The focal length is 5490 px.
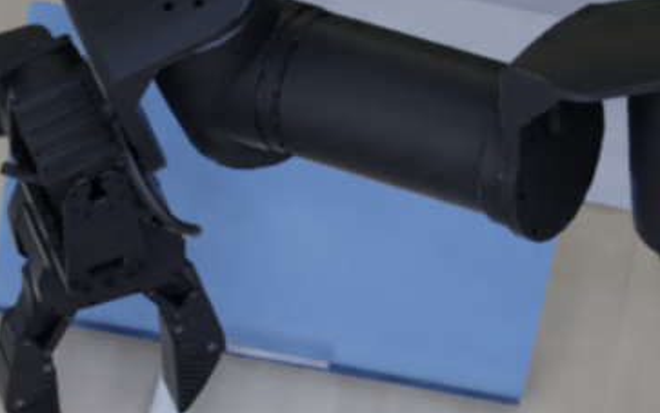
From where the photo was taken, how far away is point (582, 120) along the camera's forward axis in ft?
8.795

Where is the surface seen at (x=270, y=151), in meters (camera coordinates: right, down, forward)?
(-0.030, -0.028, 2.769)

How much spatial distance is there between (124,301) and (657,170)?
556 mm

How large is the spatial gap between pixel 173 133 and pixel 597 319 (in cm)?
33.1

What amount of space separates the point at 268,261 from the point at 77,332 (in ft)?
0.409

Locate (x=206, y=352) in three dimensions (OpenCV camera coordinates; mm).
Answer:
(-66, 78, 2940)

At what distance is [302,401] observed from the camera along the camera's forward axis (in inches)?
122.72

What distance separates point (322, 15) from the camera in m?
2.726

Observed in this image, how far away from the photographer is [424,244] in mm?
3077

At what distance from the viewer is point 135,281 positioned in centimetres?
285.5

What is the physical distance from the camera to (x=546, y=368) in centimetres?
318.7

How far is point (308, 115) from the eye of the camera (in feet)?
8.864

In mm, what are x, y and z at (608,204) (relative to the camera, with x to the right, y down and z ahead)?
(170, -1, 3350)

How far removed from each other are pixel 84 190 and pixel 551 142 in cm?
24.3

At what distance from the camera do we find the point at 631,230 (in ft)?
10.935

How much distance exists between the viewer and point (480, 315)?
3.105m

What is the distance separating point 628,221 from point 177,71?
0.683 m

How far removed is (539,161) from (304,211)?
0.435 metres
